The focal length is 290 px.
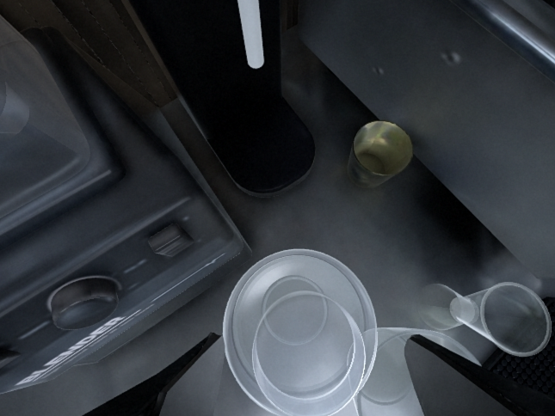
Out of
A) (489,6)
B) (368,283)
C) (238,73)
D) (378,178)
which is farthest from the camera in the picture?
(368,283)

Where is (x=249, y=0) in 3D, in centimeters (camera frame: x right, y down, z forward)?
(-1.3, -9.7, 13.2)

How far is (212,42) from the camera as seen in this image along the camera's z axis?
0.21 meters

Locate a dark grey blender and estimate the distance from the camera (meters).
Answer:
(58, 257), 0.158 meters

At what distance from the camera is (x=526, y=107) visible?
174 millimetres

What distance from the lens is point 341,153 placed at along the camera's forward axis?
0.34 metres

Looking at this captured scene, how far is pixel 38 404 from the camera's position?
28.5 cm

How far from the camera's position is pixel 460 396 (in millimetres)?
82

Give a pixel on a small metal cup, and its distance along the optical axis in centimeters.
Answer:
(382, 138), 30.3 centimeters

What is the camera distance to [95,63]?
232 mm

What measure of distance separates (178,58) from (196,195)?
108mm

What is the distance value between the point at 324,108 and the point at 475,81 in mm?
183

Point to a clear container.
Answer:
(317,303)

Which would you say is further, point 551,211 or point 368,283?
point 368,283

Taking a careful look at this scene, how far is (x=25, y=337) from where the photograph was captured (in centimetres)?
17.0

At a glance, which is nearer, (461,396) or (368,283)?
(461,396)

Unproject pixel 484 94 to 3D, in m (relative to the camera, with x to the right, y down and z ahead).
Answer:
(0.141, -0.078, 0.191)

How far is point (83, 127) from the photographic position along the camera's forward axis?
0.16 meters

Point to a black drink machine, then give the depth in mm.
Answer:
(220, 36), 209 mm

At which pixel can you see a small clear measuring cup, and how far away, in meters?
[530, 321], 0.204 meters

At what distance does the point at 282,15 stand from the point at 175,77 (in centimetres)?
26.4

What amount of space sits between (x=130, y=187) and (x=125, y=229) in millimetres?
23
